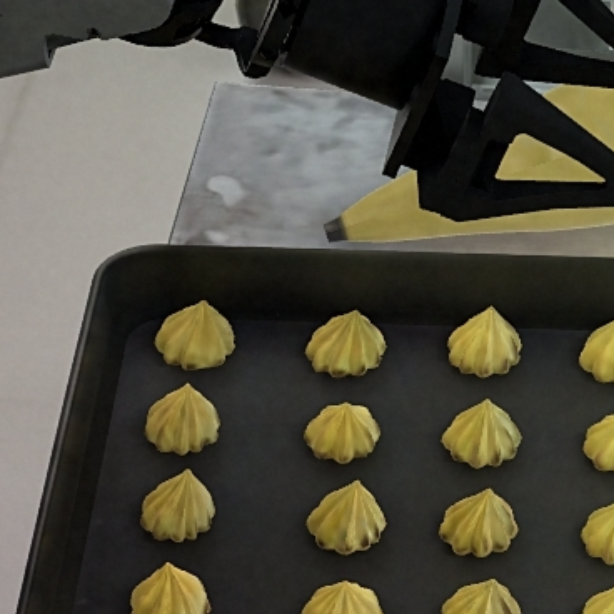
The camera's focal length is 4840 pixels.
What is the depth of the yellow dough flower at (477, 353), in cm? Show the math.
Actual span: about 3.1 cm
Edges: (460, 371), (508, 323)
Apparent span = sqrt((508 - 460)^2 + (371 - 323)^2) = 68 px
Distance = focal length * actual span / apparent span = 4840 * 3.1 / 68 = 220.6 cm
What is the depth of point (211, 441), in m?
2.100
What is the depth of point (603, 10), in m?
2.061
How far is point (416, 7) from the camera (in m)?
1.997
